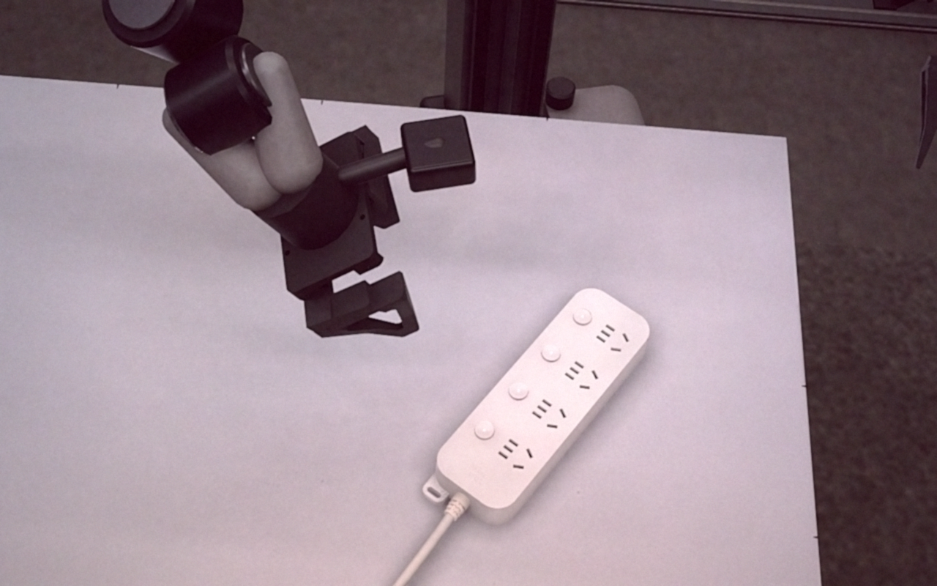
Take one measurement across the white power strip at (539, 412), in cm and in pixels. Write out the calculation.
Actual span ≈ 7.2 cm
Edge pixels: (500, 380), (574, 440)
Span in pixels = √((574 - 500)² + (440 - 380)²) = 95 px
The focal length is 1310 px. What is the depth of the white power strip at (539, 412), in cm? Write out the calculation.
Depth = focal length · actual span / span in pixels = 1310 · 7.2 / 95 = 99.3 cm
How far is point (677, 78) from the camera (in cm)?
206.3
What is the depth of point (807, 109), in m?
2.039
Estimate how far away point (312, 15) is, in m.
2.106
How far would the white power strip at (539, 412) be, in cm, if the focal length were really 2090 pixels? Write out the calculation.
Depth = focal length · actual span / span in pixels = 2090 · 7.2 / 95 = 158.4 cm
